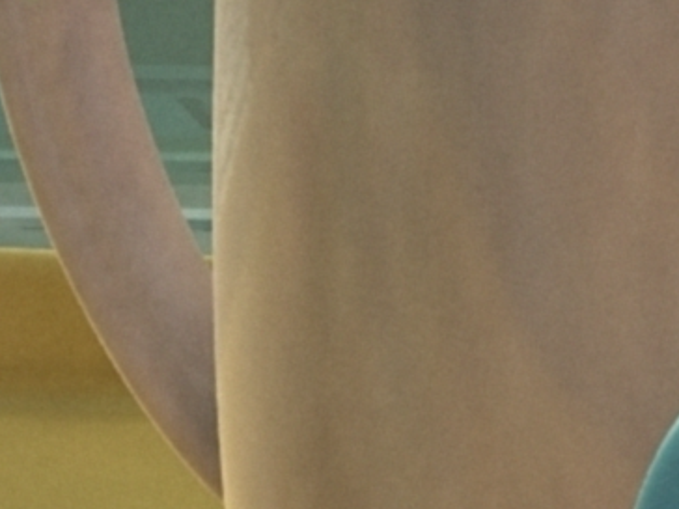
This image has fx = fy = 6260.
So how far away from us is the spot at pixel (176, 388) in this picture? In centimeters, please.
52.0cm
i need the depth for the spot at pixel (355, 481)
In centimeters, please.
46.7cm
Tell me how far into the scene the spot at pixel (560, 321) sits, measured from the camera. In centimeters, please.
45.4cm
